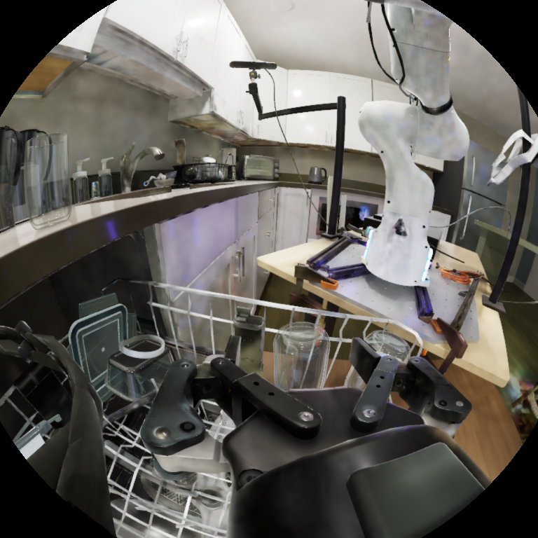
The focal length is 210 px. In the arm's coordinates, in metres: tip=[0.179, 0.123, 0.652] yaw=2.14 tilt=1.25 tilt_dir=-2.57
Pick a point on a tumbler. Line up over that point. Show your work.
Tumbler: at (52, 199)
Going straight down, the gripper lands at: (267, 477)
Gap right in the image ~ -0.282 m
Gap up in the image ~ 0.045 m
Image right, in the arm's axes = (cos(yaw), sin(yaw)) = (cos(2.14), sin(2.14)) = (-0.539, 0.842)
Image up, in the arm's axes = (-sin(yaw), cos(yaw)) = (-0.842, -0.539)
Move = gap right * image right + gap up * image up = -0.282 * (-0.539, 0.842) + 0.045 * (-0.842, -0.539) = (0.114, -0.262) m
Goal = tip + move = (0.179, 0.123) + (0.114, -0.262) = (0.293, -0.139) m
Distance to move = sqrt(0.114**2 + (-0.262)**2) = 0.286 m
Lined up to begin with (within 0.02 m)? 0.286 >= 0.02, so no
